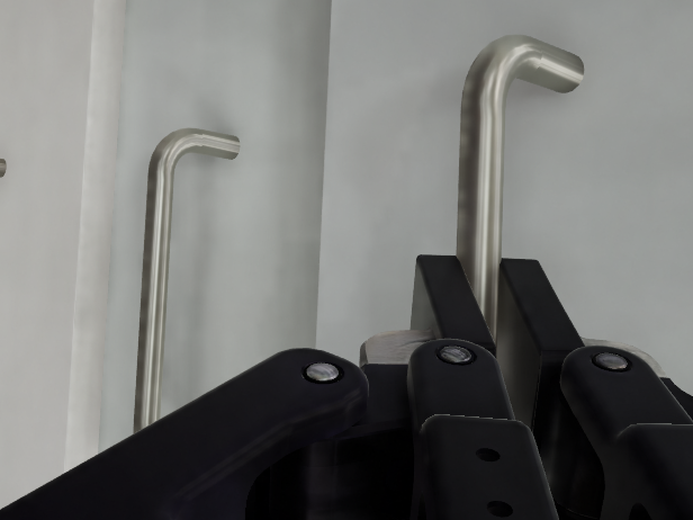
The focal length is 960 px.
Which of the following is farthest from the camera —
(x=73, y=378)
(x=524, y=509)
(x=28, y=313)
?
(x=28, y=313)

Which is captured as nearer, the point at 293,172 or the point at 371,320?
the point at 371,320

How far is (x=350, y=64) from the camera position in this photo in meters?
0.235

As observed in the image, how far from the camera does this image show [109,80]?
0.364 m

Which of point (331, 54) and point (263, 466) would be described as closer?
point (263, 466)

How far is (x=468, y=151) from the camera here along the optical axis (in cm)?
16.8

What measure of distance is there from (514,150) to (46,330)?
0.758 feet

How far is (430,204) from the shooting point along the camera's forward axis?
0.701ft

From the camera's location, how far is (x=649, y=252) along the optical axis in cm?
17.6

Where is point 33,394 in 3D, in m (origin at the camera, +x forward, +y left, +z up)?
(0.371, 0.121, -0.052)

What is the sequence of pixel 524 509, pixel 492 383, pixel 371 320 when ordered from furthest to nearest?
pixel 371 320 > pixel 492 383 > pixel 524 509

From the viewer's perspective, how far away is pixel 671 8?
17.6 cm

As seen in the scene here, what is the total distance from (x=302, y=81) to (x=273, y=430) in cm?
19.5

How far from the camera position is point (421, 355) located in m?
0.127

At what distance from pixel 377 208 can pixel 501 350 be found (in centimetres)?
7.0

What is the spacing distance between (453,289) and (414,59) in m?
0.082

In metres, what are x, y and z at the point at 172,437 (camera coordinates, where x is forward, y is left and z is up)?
(0.106, 0.019, -0.020)

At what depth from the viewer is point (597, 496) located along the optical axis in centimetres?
13.0

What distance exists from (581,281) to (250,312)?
0.451 ft

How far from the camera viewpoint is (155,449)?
0.340 ft

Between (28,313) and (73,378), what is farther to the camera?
(28,313)

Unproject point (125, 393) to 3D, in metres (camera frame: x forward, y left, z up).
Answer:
(0.346, 0.080, -0.048)

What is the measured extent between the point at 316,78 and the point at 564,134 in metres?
0.113
